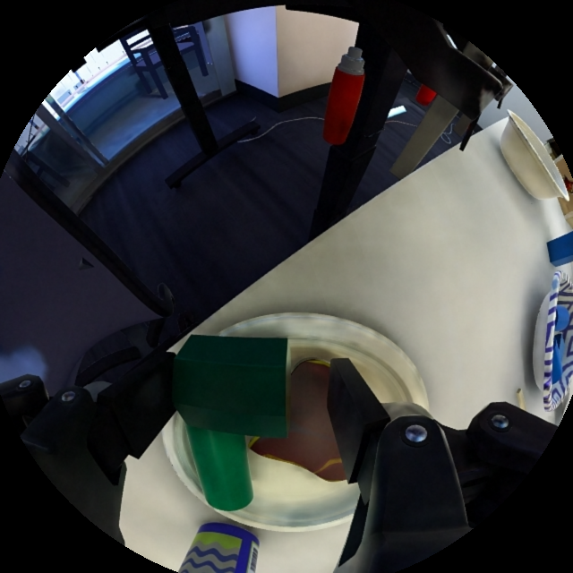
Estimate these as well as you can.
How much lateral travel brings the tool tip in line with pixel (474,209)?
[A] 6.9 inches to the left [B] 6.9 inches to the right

B

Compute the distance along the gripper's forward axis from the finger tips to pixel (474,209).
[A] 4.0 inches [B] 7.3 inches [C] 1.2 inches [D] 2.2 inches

D

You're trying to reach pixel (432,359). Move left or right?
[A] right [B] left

A

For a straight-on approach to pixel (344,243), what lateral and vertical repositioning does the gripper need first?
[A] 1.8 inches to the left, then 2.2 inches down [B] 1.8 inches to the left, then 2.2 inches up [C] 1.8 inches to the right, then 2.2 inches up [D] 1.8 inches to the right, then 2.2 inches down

C

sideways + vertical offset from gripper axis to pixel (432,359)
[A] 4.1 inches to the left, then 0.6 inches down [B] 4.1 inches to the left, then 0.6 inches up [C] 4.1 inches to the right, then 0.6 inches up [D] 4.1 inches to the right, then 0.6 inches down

D

